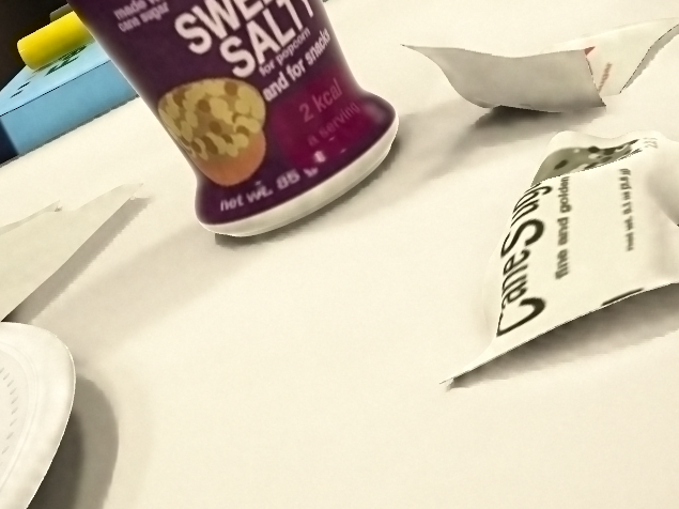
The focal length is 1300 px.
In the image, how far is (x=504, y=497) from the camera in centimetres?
14.5

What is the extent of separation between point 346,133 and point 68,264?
0.314ft

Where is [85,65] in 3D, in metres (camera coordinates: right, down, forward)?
(-0.096, -0.071, 0.491)

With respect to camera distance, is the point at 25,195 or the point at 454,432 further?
the point at 25,195

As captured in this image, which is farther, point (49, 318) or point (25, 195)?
point (25, 195)

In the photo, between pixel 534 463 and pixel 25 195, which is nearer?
pixel 534 463

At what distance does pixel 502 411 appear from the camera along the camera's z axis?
16.2 centimetres

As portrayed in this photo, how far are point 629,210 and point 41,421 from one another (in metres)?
0.094

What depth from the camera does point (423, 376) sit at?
0.180 metres

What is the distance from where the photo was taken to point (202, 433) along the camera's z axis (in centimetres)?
19.9

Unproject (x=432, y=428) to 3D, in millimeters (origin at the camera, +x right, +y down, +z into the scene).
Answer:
(12, 22, 166)

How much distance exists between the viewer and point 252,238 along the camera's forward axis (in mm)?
270

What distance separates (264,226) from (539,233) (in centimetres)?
9.7

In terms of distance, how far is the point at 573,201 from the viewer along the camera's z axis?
0.579 feet

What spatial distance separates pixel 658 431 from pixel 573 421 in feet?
0.040

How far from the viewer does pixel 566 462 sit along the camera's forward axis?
14.5 cm

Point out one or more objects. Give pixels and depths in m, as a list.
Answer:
- purple bottle [198,49]: 0.249 m
- folded sugar sachet [602,58]: 0.249 m
- cane sugar sachet [585,253]: 0.168 m

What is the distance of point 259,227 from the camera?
264mm
